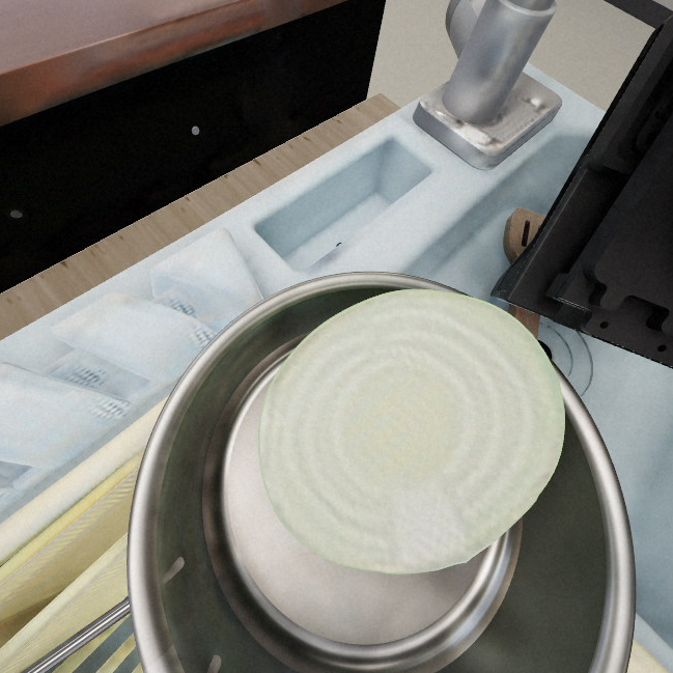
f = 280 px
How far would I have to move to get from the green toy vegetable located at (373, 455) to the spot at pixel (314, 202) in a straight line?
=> 12.5 cm
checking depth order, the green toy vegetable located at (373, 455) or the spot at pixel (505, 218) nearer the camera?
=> The green toy vegetable located at (373, 455)
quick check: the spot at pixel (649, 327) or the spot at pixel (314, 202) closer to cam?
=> The spot at pixel (649, 327)
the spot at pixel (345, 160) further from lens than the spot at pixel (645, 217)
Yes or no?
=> Yes
